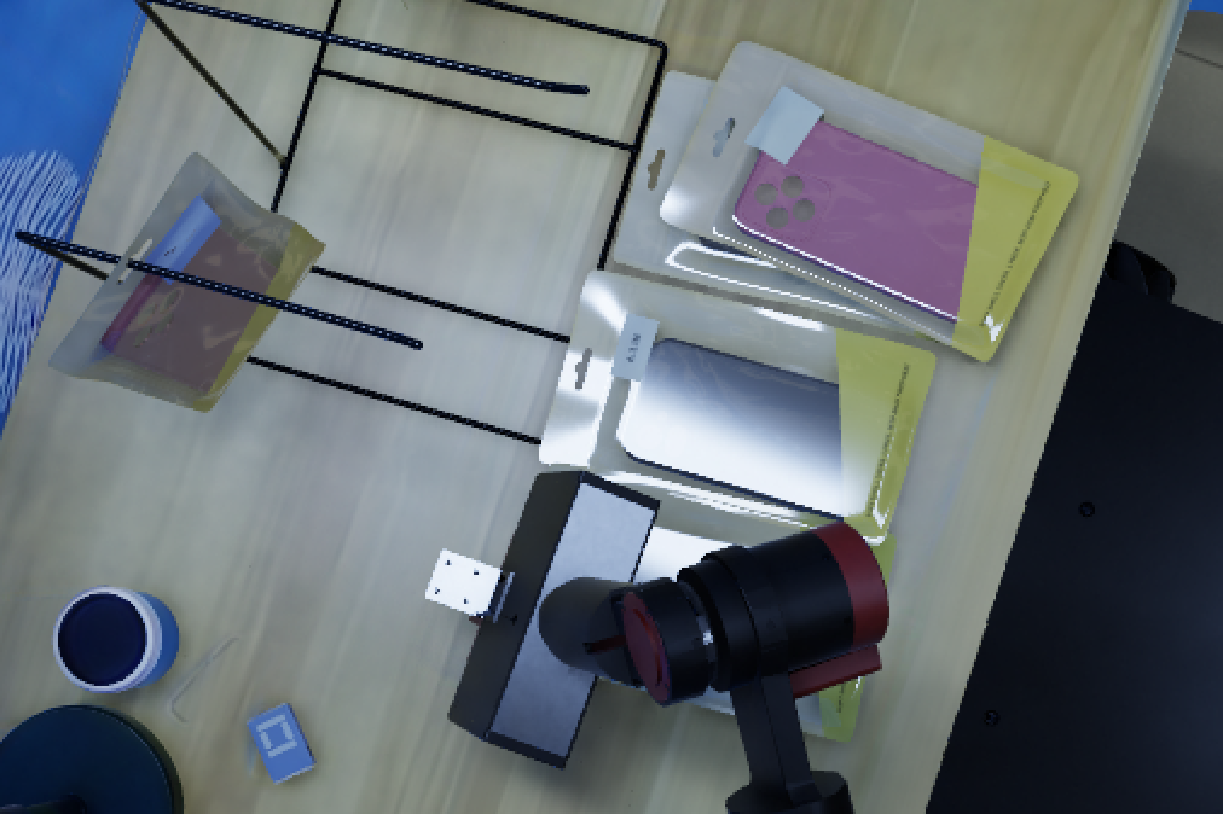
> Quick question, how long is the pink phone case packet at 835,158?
Probably 0.212m.
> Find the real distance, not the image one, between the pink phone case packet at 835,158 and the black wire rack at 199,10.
About 0.402m, straight-line.
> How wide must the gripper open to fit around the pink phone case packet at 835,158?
0.117m wide.
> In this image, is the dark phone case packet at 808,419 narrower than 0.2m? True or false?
True
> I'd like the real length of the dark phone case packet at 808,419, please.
It measures roughly 0.210m.
